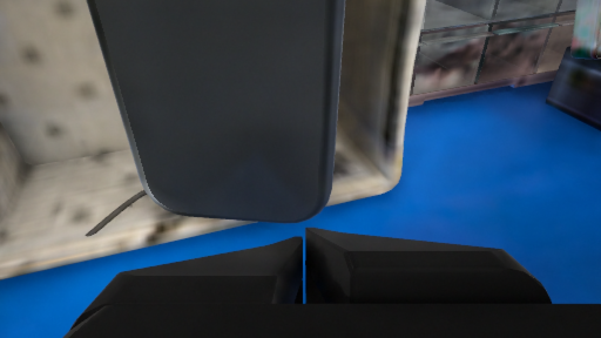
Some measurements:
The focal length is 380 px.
**Question:** You're trying to reach the surface at <249, 217>. Move left or right?
**Answer:** Confirmed: left.

**Question:** From the wrist camera view, how far is the surface at <123, 170> from the fingertips?
**Answer:** It's 174 millimeters.

**Question:** Teleop check — nudging the hand 200 millimeters forward, would it still be short of the surface at <249, 217>? (Y/N)
**Answer:** N

**Question:** What is the separation between the fingertips and the surface at <56, 254>?
**Answer:** Close to 150 millimeters.

